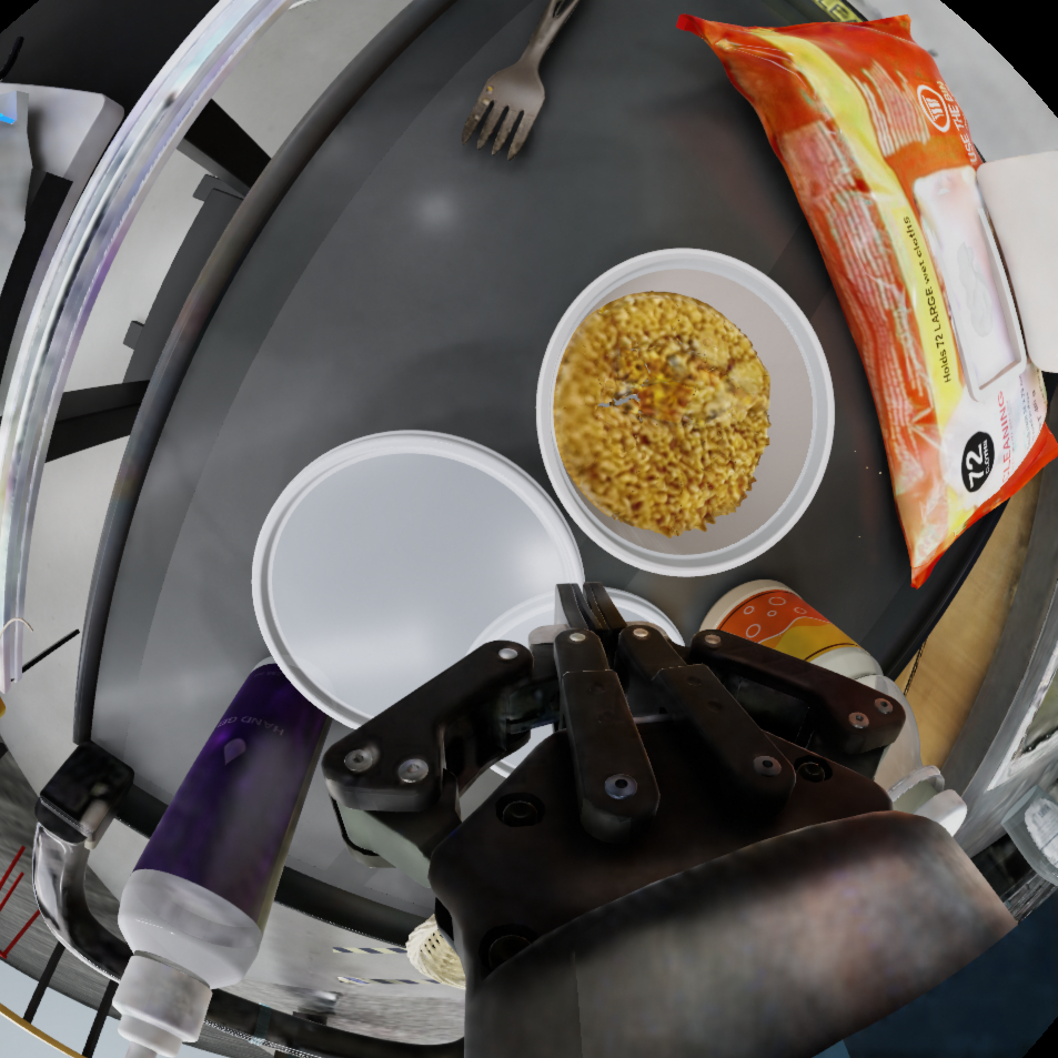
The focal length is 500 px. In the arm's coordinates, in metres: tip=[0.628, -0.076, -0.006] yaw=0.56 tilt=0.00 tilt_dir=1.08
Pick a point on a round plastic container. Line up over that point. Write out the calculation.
Round plastic container: at (794, 486)
Going straight down, the gripper lands at: (554, 558)
Offset right in the image: about 0.092 m
Offset up in the image: about 0.040 m
Image right, in the arm's axes = (cos(yaw), sin(yaw)) = (cos(0.56), sin(0.56)) = (0.847, 0.531)
Image up, in the arm's axes = (-sin(yaw), cos(yaw)) = (-0.531, 0.847)
Move = offset right * image right + offset up * image up = 0.092 * (0.847, 0.531) + 0.040 * (-0.531, 0.847) = (0.057, 0.083) m
New position = tip + move = (0.628, -0.076) + (0.057, 0.083) = (0.685, 0.007) m
Distance to move = sqrt(0.057^2 + 0.083^2) = 0.101 m
Lined up before moving (within 0.02 m)? 0.101 >= 0.02, so no
